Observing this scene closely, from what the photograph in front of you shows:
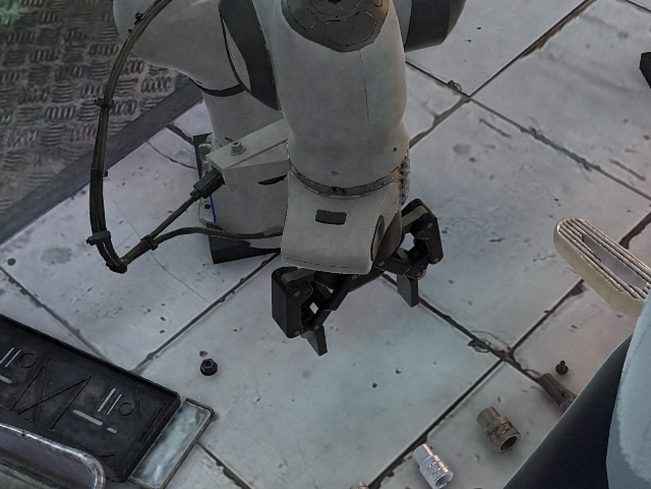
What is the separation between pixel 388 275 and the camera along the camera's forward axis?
136.6 cm

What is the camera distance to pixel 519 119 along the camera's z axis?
1519mm

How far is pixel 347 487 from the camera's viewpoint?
3.900ft

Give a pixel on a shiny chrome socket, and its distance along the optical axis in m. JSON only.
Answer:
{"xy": [426, 462], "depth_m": 1.172}

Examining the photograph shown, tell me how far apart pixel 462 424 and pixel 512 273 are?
0.21 meters

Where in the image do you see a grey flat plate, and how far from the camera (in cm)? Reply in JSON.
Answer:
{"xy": [168, 452], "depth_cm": 122.9}

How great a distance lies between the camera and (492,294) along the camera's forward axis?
4.381 feet

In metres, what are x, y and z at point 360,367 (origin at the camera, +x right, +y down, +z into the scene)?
(0.039, 0.137, 1.284)

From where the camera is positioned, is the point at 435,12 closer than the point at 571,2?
Yes

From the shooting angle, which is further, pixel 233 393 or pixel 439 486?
pixel 233 393

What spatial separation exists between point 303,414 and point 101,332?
0.881 ft

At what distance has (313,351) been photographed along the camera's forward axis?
130.3cm

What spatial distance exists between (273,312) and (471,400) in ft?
1.27

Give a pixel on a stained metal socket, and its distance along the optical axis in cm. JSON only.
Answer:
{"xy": [488, 418], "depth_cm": 119.8}

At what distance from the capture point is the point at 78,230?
1.45m

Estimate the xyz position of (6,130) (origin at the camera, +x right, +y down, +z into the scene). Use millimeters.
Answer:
(-438, -156, 1585)

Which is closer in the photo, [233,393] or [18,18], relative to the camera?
[233,393]

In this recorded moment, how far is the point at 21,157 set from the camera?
5.080ft

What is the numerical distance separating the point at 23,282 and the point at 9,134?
0.889 feet

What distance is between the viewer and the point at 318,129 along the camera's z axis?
76.3cm
